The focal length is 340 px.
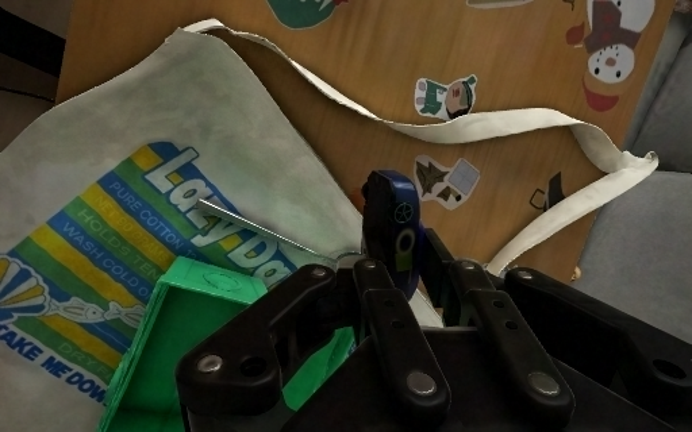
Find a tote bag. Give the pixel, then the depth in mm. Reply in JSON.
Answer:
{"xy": [84, 224], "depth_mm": 224}

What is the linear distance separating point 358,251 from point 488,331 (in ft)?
0.687

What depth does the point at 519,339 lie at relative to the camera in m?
0.082

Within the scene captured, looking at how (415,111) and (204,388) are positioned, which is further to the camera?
(415,111)

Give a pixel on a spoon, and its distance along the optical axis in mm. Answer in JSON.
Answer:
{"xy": [211, 207], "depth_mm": 242}

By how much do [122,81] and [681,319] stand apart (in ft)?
4.117

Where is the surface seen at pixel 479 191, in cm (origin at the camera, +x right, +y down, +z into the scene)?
(12.9, -2.4, 32.9)

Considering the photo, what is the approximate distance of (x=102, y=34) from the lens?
0.212 metres

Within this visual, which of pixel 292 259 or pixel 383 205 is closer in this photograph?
pixel 383 205

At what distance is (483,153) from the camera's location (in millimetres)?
322

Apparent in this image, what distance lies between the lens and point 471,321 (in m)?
0.101

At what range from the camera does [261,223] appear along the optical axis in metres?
0.264

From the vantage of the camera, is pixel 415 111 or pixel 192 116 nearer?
pixel 192 116

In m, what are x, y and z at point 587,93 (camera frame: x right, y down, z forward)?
(0.246, -0.125, 0.347)

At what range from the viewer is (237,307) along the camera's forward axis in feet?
0.879

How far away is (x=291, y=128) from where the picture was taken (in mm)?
247

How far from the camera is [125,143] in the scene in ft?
0.718

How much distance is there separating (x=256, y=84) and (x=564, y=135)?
0.309 meters

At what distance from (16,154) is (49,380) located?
157mm
